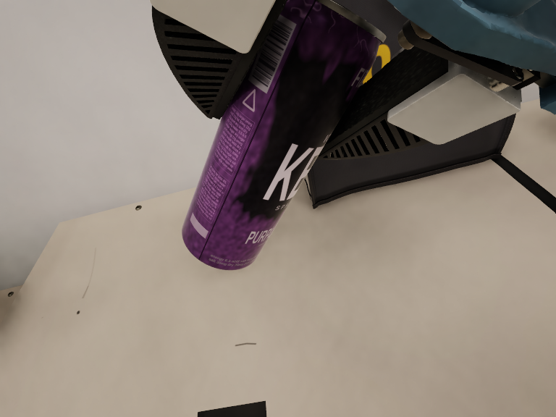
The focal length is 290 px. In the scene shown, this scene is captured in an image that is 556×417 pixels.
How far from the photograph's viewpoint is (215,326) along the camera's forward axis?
13.87 inches

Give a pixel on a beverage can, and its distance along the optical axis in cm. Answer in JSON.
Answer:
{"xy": [321, 51], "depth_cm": 11.3}

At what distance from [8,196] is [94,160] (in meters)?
0.182

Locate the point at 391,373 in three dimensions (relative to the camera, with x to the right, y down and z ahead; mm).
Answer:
(108, 158, 279)

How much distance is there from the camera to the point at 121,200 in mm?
564

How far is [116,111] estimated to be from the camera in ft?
1.475

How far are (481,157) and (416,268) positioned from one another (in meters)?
0.225

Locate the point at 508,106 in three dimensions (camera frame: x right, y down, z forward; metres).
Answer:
(0.083, -0.037, 0.106)

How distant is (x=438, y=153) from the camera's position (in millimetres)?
425

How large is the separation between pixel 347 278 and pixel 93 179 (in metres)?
0.469

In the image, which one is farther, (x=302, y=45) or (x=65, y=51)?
(x=65, y=51)

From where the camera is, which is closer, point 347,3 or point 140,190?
point 347,3

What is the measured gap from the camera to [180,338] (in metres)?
0.350

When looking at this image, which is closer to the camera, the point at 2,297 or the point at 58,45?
the point at 58,45

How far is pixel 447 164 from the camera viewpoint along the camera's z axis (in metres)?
0.444

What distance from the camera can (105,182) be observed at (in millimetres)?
532

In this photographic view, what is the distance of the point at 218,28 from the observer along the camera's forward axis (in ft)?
0.310

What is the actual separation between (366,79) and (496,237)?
24.8cm
